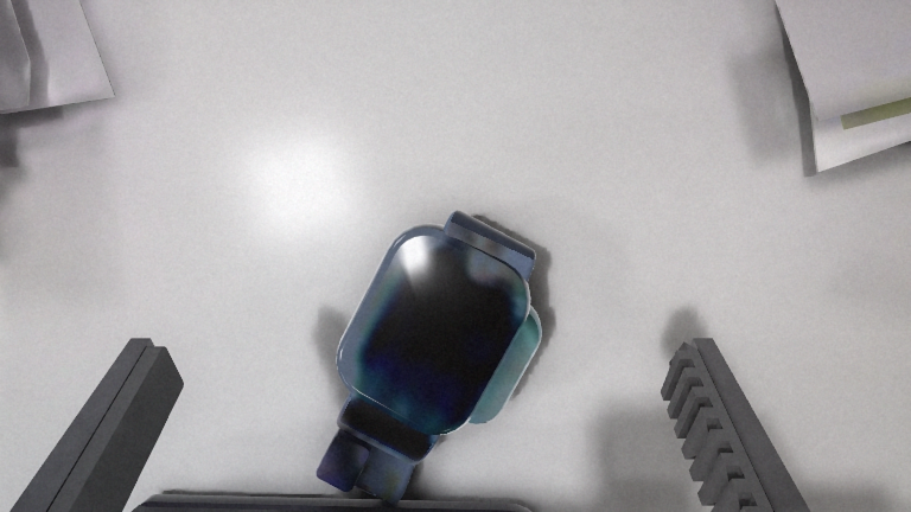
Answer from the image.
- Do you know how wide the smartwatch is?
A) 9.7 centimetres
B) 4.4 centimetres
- B) 4.4 centimetres
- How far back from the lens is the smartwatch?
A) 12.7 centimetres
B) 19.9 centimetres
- A) 12.7 centimetres
